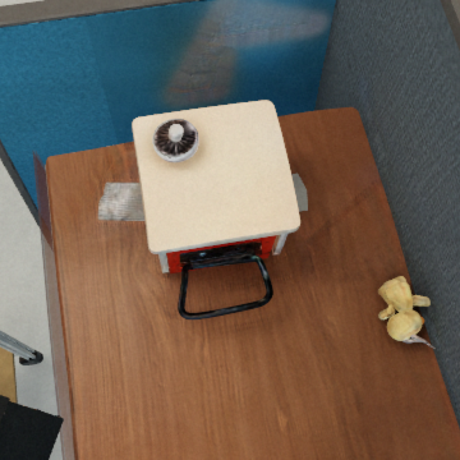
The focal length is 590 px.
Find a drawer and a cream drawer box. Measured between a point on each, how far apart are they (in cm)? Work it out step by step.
Drawer: at (251, 245), depth ≈ 62.2 cm
Cream drawer box: at (202, 191), depth ≈ 59.5 cm
Difference in the image plane ≈ 7.5 cm
Depth difference = 62.2 - 59.5 = 2.7 cm
Distance = √(difference in the image plane² + depth difference²) = √(7.5² + 2.7²) = 8.0 cm
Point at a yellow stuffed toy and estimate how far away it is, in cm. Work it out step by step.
Location: (408, 317)
Opposite edges: (400, 276), (408, 343)
Apparent span = √((408 - 400)² + (343 - 276)²) = 67 px
Physical span ≈ 7.3 cm
Depth = focal length · physical span / apparent span = 590 · 7.3 / 67 = 64.3 cm
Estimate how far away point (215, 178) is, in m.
0.601
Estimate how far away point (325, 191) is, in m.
0.712
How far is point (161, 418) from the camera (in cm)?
61.7
